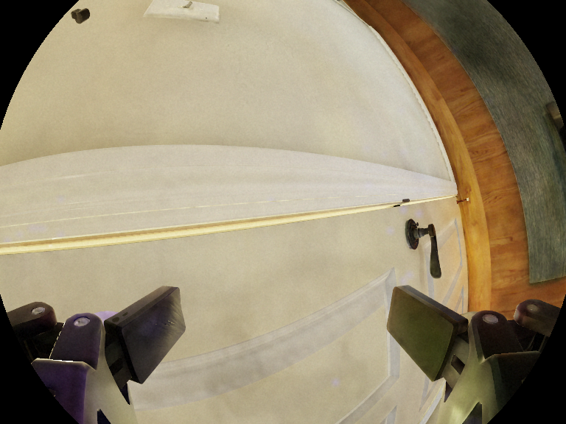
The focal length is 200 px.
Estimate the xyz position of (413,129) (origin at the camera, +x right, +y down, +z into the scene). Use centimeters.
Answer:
(46.4, -29.4, 57.5)

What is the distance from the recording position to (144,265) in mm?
128

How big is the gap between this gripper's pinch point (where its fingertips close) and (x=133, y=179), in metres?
0.138

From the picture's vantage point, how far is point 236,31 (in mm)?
234

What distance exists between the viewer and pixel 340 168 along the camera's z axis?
0.247 meters

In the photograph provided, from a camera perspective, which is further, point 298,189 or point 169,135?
point 298,189

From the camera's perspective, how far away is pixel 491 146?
644mm

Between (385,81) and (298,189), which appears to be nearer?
(298,189)

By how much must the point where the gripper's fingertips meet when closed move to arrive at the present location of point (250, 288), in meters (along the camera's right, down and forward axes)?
(-0.030, 0.026, 0.087)

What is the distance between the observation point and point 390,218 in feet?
1.063

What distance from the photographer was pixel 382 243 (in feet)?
0.963

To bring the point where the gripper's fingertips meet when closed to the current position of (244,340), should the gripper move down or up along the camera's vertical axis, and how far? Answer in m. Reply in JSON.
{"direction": "down", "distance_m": 0.073}

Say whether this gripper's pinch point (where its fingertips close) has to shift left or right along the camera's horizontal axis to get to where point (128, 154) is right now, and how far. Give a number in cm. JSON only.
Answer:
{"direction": "left", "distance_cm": 12.1}

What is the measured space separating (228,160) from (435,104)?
54.01 inches

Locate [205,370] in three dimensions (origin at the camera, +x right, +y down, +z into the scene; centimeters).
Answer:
(-7.0, 14.4, 13.6)

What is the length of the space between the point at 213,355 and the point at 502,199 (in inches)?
52.94

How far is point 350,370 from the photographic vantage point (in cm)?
20.7

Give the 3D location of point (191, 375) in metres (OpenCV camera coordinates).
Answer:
(-0.082, 0.146, 0.127)

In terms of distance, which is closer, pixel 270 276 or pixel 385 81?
pixel 270 276

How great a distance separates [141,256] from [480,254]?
1.401 m

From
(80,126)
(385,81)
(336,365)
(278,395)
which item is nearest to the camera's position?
(80,126)

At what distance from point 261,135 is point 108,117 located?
0.536ft

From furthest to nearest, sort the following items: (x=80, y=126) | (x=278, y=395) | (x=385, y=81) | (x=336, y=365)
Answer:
(x=385, y=81), (x=336, y=365), (x=278, y=395), (x=80, y=126)

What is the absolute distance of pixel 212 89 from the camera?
0.190m

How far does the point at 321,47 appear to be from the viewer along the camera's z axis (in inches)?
14.38

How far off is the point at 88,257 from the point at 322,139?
0.962 feet

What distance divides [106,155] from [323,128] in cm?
26.3
